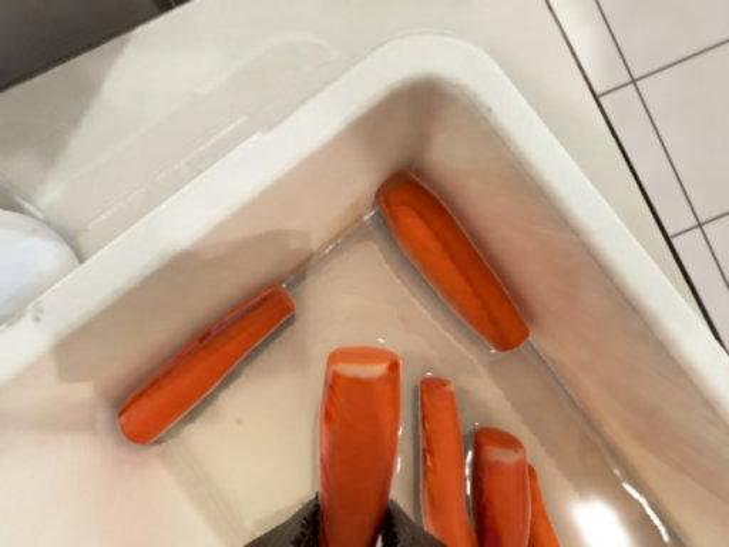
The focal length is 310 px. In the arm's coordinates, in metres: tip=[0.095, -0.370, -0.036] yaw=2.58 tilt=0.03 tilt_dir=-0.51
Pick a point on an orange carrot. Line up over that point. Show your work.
Orange carrot: at (462, 264)
Where the gripper would land: (358, 443)
Offset right in the picture ≈ 0.057 m
Offset up in the picture ≈ 0.110 m
Picture right, in the arm's axes = (cos(yaw), sin(yaw)) = (cos(2.58), sin(2.58)) = (-0.846, 0.533)
Picture up, in the arm's axes = (-sin(yaw), cos(yaw)) = (-0.533, -0.846)
Move = offset right × picture right + offset up × picture up = 0.057 × (-0.846, 0.533) + 0.110 × (-0.533, -0.846) = (-0.107, -0.063) m
Target = tip + move = (0.095, -0.370) + (-0.107, -0.063) = (-0.012, -0.433) m
Distance to move = √((-0.107)² + (-0.063)²) = 0.124 m
Already lined up (within 0.02 m)? 0.124 ≥ 0.02, so no
